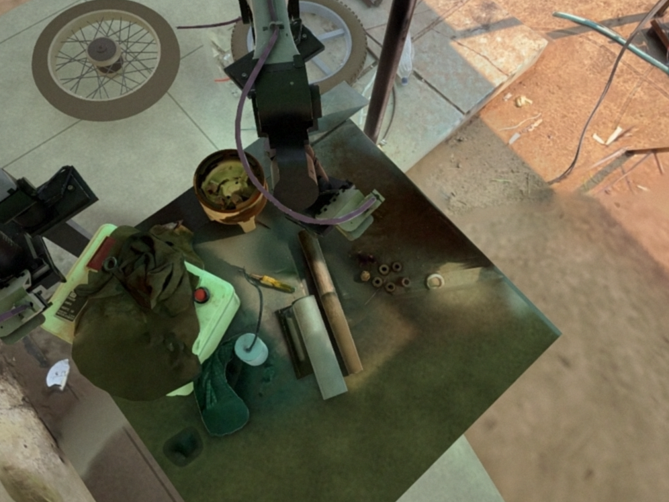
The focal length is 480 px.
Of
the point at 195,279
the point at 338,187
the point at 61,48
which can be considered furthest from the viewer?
the point at 61,48

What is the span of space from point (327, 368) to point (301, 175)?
42.5 centimetres

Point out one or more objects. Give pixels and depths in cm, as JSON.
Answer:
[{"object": "spoked motorcycle wheel", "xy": [72, 20], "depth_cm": 206.3}, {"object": "grey pipe", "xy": [303, 308], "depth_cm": 90.1}, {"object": "dark metal pole", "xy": [388, 58], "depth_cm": 91.8}, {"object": "dark rag", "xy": [157, 361], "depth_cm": 79.6}]

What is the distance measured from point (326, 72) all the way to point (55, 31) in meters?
1.166

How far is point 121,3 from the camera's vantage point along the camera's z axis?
6.849 ft

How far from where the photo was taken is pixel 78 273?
33.66 inches

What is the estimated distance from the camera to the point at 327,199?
2.269 feet

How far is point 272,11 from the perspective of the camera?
0.618 meters

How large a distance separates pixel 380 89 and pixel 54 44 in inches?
67.99

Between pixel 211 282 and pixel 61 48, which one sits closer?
pixel 211 282

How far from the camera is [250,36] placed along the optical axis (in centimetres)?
212.5

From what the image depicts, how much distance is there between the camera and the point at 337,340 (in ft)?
2.974

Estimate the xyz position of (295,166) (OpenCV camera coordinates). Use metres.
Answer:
(-0.046, -0.100, 0.565)

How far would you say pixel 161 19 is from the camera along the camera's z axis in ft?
6.819

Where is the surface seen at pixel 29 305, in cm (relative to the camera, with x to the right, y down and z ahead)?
(-32.5, 5.8, 50.8)

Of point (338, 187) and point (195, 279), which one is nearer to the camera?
point (338, 187)

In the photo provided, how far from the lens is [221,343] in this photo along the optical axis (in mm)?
896

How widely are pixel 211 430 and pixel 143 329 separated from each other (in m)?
0.218
